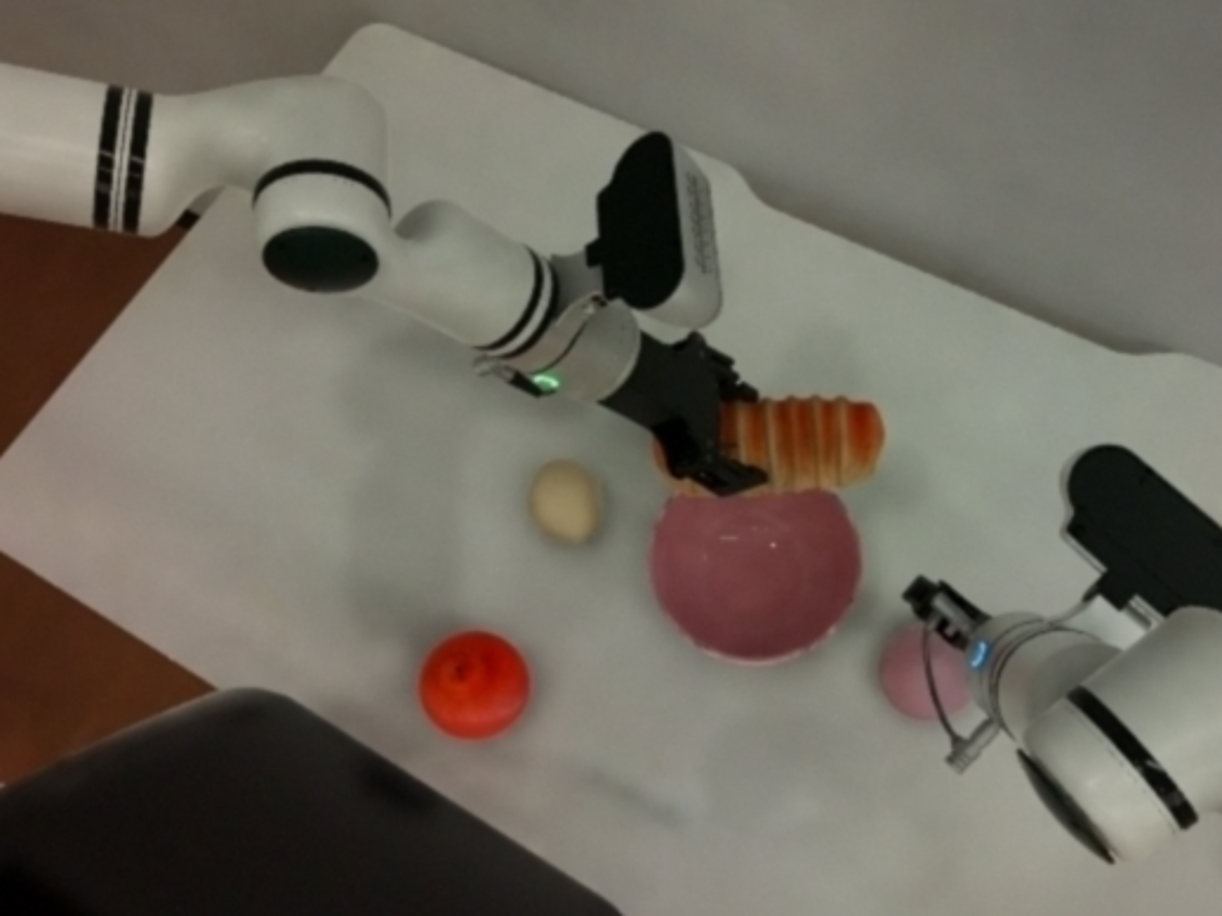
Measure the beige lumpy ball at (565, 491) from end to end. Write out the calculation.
Real size ≈ 6.2 cm
Edges: (565, 459), (565, 541)
Apparent size = 541 − 459 = 82 px
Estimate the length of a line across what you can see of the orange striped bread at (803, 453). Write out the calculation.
Real size ≈ 5.9 cm
Edges: (799, 398), (807, 489)
Apparent size = √((807 − 799)² + (489 − 398)²) = 91 px
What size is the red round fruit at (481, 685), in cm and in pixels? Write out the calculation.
Real size ≈ 7.7 cm
Edges: (419, 685), (529, 685)
Apparent size = 529 − 419 = 110 px
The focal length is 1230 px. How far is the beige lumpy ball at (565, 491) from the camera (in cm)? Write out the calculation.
Distance = focal length × real size ÷ apparent size = 1230 × 6.2 ÷ 82 = 93.0 cm
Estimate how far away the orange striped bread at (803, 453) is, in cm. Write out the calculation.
Distance = focal length × real size ÷ apparent size = 1230 × 5.9 ÷ 91 = 79.7 cm
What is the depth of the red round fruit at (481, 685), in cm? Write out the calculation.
Distance = focal length × real size ÷ apparent size = 1230 × 7.7 ÷ 110 = 86.1 cm
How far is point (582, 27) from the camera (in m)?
1.028
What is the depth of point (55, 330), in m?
1.971
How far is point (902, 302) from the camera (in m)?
1.007
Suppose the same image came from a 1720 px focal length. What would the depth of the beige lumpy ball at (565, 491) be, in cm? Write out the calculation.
Distance = focal length × real size ÷ apparent size = 1720 × 6.2 ÷ 82 = 130.0 cm
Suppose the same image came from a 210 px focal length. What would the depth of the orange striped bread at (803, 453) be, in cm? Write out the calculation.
Distance = focal length × real size ÷ apparent size = 210 × 5.9 ÷ 91 = 13.6 cm
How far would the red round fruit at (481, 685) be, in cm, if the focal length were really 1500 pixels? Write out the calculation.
Distance = focal length × real size ÷ apparent size = 1500 × 7.7 ÷ 110 = 105.0 cm
